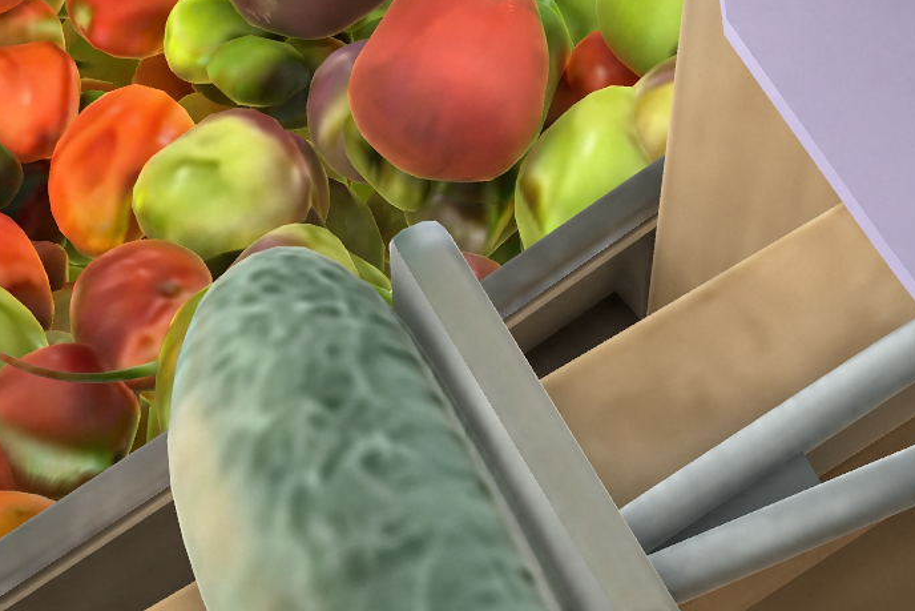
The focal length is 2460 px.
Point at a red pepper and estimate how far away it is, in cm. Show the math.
Pixel: (415, 71)
Endpoints: (381, 20), (541, 121)
Size in the image = √((541 - 381)² + (121 - 20)²) = 189 px
Physical size ≈ 4.5 cm
Depth = focal length × physical size / size in the image = 2460 × 4.5 / 189 = 58.6 cm
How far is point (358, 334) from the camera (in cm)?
35.9
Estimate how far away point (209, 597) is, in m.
0.35
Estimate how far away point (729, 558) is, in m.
0.36
